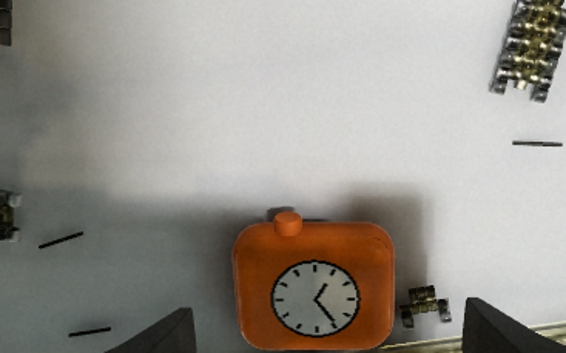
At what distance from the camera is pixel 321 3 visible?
0.581 feet

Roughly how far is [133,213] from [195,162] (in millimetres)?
22

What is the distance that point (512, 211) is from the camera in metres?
0.19

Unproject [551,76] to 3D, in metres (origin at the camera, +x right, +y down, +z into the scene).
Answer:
(0.062, -0.023, 0.177)

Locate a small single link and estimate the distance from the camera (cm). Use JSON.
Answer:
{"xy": [429, 299], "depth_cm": 20.2}

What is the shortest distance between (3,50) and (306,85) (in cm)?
7.0

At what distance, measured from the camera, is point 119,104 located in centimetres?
19.0

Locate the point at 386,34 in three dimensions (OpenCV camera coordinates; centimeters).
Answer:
(2.4, -3.2, 17.9)

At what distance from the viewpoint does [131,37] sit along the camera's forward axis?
18.3cm

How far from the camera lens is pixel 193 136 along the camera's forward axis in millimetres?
192

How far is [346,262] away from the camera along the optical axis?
18.8cm

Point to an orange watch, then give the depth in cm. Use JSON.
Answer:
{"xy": [329, 273], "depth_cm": 19.0}

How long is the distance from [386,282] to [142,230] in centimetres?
6.4

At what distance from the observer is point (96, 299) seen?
21.2 cm

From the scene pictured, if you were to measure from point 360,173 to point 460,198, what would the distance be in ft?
0.09

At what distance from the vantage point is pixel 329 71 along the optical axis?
0.18 meters
